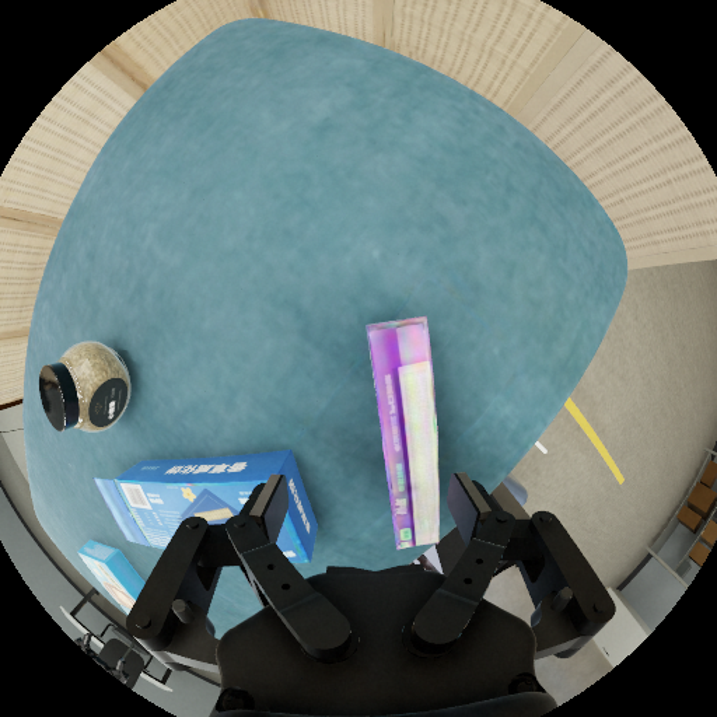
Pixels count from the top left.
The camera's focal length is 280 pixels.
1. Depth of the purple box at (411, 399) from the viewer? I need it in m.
It's 0.177 metres away.
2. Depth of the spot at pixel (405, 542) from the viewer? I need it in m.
It's 0.194 metres away.
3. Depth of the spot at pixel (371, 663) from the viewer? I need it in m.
It's 0.036 metres away.
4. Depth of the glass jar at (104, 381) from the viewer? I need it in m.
It's 0.188 metres away.
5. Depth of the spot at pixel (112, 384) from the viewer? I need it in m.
It's 0.201 metres away.
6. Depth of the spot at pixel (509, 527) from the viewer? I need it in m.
It's 0.080 metres away.
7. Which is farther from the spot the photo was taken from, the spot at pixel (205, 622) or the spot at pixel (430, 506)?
Farther: the spot at pixel (430, 506)
